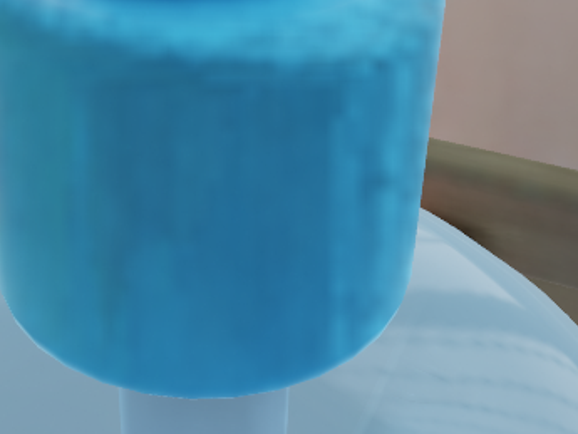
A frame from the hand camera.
What distance separates pixel [356, 66] from the camera? I need it in inches. Roughly 2.8 inches.
Pixel [146, 307] — depth? I need it in inches. Roughly 3.1 inches.
What's the 3D distance pixel [273, 356] to pixel [356, 66]? I need it in inches. Roughly 0.9 inches.
